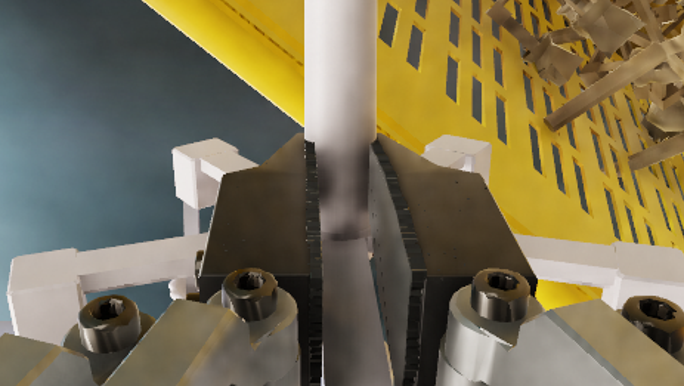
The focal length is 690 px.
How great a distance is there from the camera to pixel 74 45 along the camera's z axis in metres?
0.73

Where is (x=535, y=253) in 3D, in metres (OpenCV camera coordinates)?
(0.032, 0.010, 0.118)

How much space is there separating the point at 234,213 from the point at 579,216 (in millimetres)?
325

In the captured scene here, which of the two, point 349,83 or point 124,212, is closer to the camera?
point 349,83

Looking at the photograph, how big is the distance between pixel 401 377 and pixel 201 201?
0.09m

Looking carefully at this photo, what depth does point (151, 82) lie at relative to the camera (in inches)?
29.33

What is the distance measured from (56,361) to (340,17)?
0.07 metres

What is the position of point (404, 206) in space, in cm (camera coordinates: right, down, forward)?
(0.8, 0.2, 8.8)

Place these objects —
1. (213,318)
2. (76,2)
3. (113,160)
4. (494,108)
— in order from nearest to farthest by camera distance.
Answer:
(213,318)
(494,108)
(76,2)
(113,160)

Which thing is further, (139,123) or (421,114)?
(139,123)

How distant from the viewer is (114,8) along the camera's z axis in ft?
2.29

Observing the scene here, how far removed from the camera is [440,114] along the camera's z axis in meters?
0.34

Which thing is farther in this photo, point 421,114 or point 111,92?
point 111,92

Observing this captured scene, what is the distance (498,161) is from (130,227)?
631mm

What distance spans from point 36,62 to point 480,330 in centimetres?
78.4

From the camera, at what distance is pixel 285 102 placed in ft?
0.93

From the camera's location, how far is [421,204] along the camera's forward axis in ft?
0.29

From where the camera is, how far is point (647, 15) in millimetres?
411

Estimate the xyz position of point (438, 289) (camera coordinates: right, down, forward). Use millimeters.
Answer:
(10, 10, 75)

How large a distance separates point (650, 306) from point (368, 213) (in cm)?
6.3

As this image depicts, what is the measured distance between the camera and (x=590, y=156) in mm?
448

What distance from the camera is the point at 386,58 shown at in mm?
334

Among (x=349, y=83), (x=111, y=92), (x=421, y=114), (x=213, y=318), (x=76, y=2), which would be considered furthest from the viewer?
(x=111, y=92)
